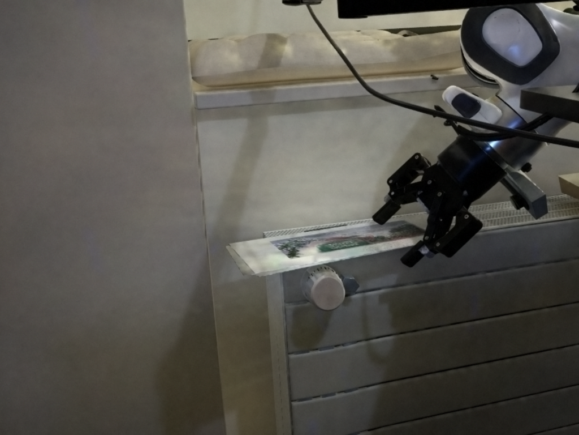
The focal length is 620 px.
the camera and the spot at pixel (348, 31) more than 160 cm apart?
No
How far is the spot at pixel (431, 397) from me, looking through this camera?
89.0 cm
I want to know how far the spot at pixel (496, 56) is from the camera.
69.4 cm
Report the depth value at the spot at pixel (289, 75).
87.9 cm
